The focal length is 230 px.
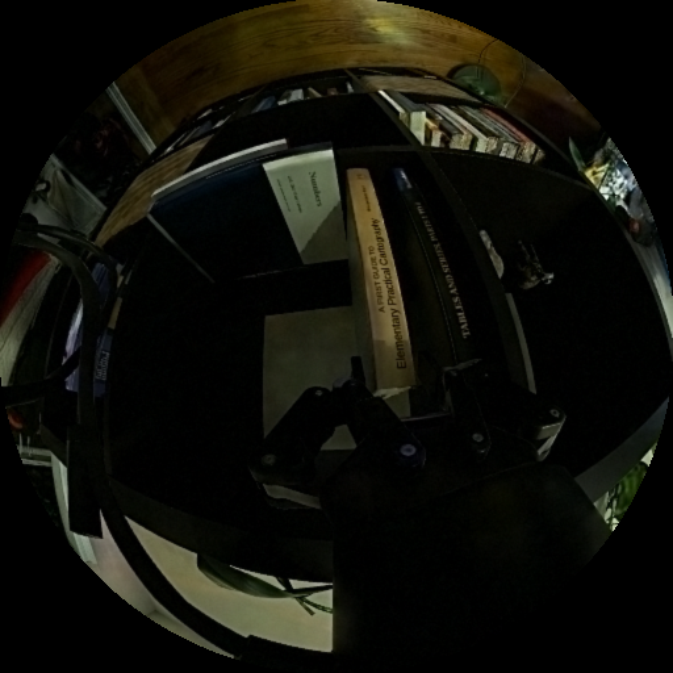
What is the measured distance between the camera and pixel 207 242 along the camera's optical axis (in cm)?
26.5

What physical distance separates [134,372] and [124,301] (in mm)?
81

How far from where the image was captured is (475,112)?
285mm

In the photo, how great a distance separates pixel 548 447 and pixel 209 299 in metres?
0.440

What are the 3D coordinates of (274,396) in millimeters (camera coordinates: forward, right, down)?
(542, -152, 146)

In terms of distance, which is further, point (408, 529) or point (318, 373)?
point (318, 373)

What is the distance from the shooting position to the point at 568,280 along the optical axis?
29.3cm

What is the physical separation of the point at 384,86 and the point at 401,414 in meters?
0.845

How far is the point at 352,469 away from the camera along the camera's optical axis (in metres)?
0.069

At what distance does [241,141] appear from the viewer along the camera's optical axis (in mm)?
406

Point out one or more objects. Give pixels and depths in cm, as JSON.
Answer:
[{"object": "animal figurine", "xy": [536, 275], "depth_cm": 30.0}, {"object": "thick book", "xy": [379, 321], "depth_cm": 15.8}]

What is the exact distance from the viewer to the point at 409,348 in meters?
0.151

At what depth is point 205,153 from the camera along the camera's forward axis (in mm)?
300

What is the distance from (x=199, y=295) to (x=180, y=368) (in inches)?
4.86

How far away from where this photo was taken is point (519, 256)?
0.369m

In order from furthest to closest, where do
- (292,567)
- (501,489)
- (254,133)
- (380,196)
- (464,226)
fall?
1. (254,133)
2. (380,196)
3. (464,226)
4. (292,567)
5. (501,489)

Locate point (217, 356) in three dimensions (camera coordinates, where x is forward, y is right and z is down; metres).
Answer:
(0.364, -0.204, 0.035)

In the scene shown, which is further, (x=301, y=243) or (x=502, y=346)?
(x=301, y=243)
